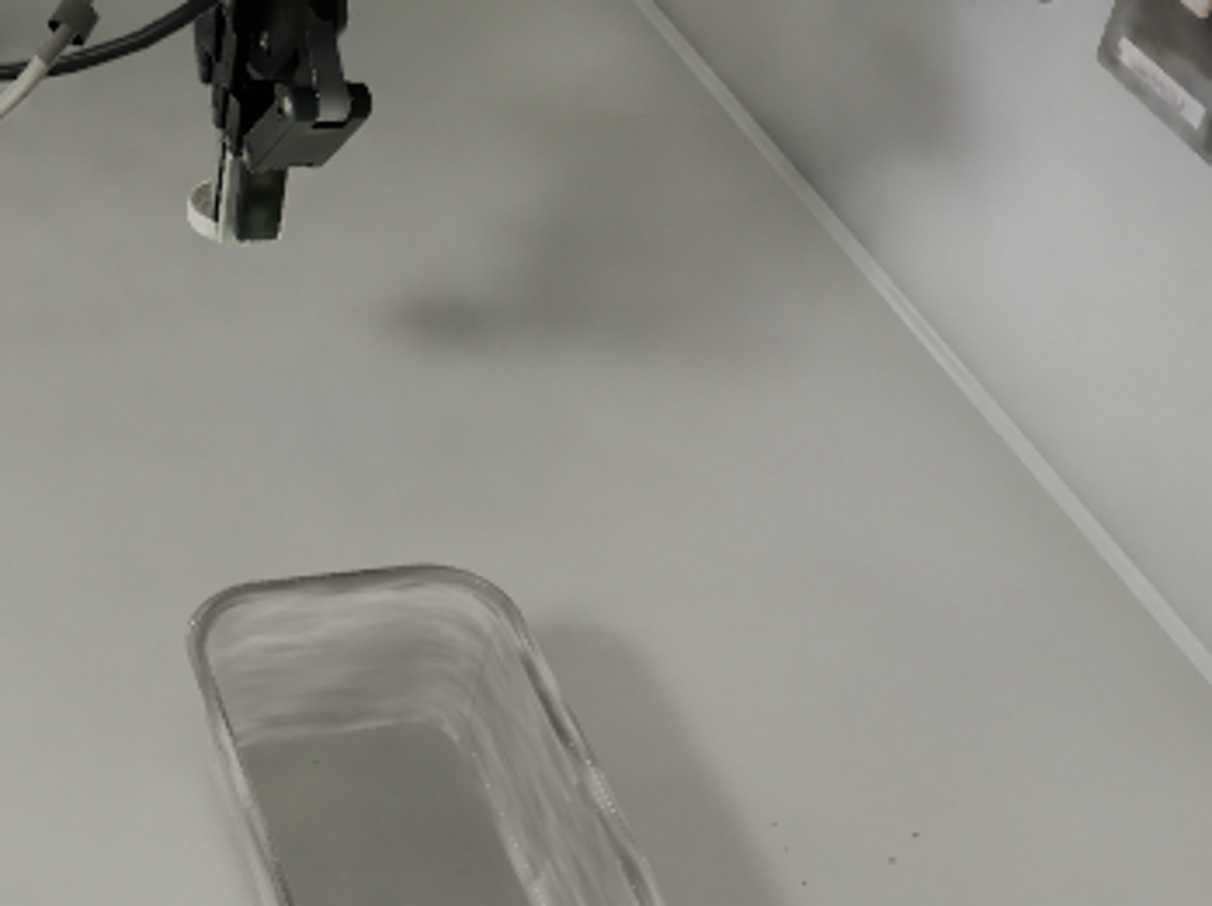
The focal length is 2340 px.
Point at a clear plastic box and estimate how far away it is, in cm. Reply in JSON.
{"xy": [369, 831], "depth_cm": 73.2}
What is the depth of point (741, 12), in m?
1.13
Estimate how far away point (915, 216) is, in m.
1.03
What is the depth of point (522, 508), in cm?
87.4
